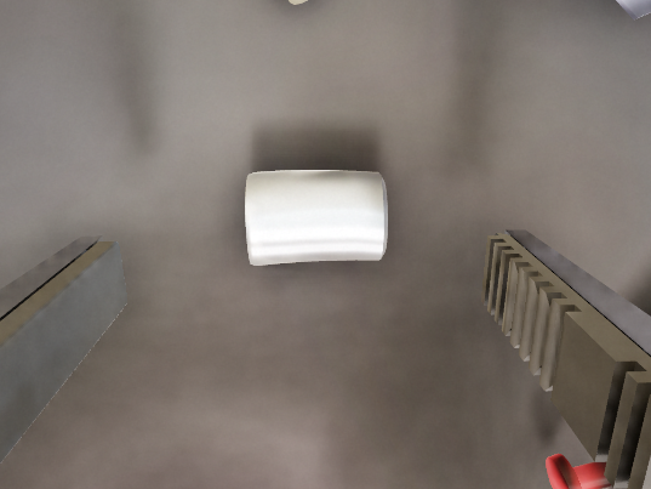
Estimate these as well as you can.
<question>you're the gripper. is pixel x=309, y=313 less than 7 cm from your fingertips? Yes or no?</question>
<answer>Yes</answer>
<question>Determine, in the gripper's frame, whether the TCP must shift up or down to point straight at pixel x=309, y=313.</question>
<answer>down</answer>
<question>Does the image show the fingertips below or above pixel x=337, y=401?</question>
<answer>Above</answer>
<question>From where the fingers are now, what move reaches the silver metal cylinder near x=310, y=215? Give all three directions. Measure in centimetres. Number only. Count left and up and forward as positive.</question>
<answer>-0.1, +0.5, +1.7</answer>
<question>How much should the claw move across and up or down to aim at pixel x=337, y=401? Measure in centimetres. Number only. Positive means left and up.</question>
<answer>-0.6, -4.3</answer>
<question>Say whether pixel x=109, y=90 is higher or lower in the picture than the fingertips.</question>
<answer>Higher</answer>
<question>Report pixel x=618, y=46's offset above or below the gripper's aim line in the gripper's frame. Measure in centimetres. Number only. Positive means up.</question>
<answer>+3.7</answer>
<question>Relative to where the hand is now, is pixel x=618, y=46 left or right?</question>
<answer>right</answer>
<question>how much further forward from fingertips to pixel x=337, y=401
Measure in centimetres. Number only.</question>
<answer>2.5</answer>
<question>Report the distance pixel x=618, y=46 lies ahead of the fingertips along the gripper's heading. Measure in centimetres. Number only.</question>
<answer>4.3</answer>
